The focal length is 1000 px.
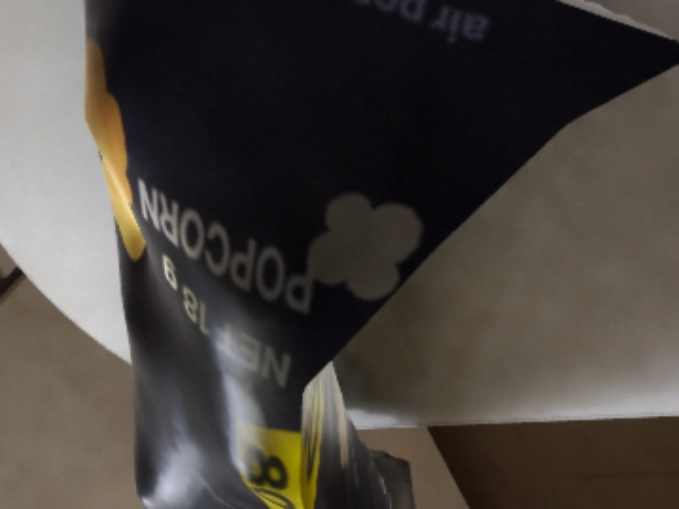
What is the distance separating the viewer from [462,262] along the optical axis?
21.8 centimetres

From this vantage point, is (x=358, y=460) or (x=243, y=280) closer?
(x=243, y=280)

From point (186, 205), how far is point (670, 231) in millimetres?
98

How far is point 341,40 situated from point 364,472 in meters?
0.127

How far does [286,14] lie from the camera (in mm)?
130

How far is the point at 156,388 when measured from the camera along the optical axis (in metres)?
0.181

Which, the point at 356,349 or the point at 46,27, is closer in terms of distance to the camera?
the point at 46,27

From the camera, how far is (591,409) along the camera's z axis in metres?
0.232

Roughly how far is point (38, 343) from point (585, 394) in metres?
0.624

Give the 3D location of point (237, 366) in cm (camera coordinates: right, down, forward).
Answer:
(-1.6, 1.7, 15.1)

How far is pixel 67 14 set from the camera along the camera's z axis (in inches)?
8.45

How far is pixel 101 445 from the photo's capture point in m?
0.821

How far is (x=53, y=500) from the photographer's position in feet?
2.526

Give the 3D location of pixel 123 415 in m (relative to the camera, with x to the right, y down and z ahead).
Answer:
(-0.186, 0.139, 0.848)

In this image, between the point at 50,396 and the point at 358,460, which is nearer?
the point at 358,460

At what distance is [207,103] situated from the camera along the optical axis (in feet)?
0.458

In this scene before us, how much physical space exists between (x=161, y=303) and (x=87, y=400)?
0.678 metres

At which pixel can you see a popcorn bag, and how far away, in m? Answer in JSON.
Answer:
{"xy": [318, 173], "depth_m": 0.134}
